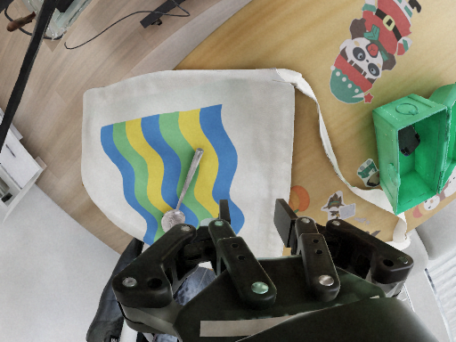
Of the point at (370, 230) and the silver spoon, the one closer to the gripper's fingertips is the silver spoon.
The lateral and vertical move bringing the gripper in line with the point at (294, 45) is 5 cm to the right and 14 cm up.
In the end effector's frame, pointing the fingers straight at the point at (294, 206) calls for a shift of 8 cm to the right and 5 cm down.
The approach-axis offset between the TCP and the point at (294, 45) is 5 cm.
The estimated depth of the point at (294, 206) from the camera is 31 cm.
